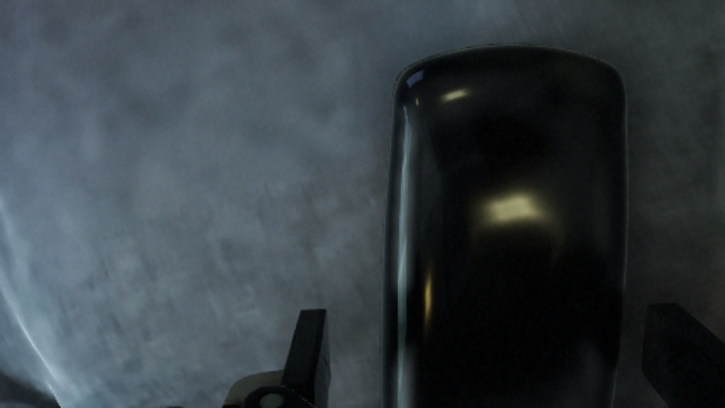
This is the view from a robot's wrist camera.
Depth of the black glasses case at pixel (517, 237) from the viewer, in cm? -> Its depth is about 13.4 cm.
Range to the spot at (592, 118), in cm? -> Its depth is about 12.9 cm.
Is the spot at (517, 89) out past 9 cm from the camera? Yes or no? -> Yes.
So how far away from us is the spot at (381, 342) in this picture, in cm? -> Looks like 15.4 cm.
